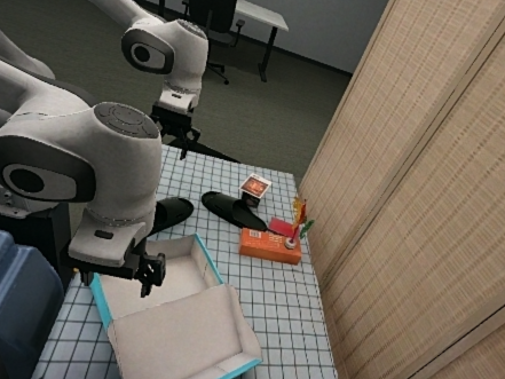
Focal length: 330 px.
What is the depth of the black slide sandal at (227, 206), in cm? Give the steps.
Physical size ≈ 26.7 cm
Endpoints: (202, 194), (266, 226)
Apparent size = √((266 − 202)² + (226 − 194)²) = 72 px
Distance from the camera = focal length × physical size / apparent size = 330 × 26.7 / 72 = 122.4 cm
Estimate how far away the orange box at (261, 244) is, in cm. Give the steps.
Physical size ≈ 21.8 cm
Endpoints: (239, 240), (301, 253)
Apparent size = √((301 − 239)² + (253 − 240)²) = 63 px
Distance from the camera = focal length × physical size / apparent size = 330 × 21.8 / 63 = 114.2 cm
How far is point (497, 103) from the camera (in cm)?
75.2
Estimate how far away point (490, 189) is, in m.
0.751
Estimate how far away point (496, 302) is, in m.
0.714
